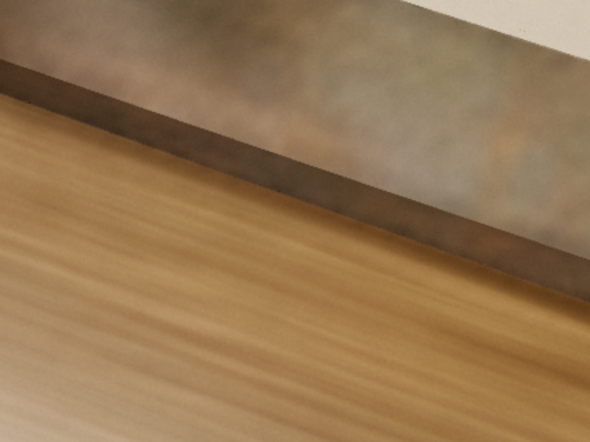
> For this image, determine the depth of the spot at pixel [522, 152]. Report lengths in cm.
20 centimetres
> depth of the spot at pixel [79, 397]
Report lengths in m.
0.19 metres
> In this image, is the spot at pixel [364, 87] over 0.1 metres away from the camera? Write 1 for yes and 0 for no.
1
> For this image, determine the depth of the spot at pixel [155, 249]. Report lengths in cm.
19 centimetres
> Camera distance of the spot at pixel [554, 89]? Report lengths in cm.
21 centimetres
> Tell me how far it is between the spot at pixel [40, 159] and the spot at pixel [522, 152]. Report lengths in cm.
8 centimetres
